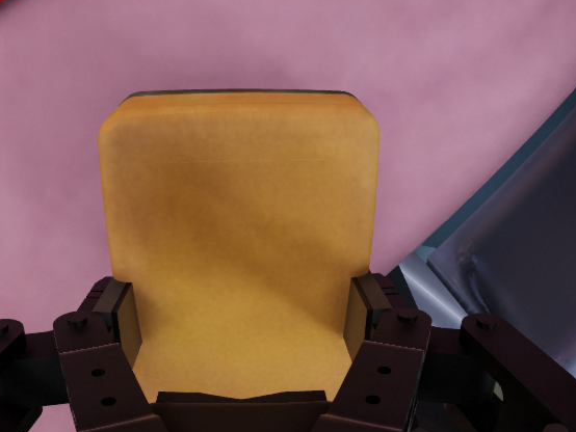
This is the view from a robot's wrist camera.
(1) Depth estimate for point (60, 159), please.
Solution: ~20.1 cm
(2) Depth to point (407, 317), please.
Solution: ~10.9 cm
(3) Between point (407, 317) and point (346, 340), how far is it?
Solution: ~3.7 cm
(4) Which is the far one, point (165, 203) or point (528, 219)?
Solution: Point (528, 219)
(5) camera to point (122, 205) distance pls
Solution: ~11.9 cm
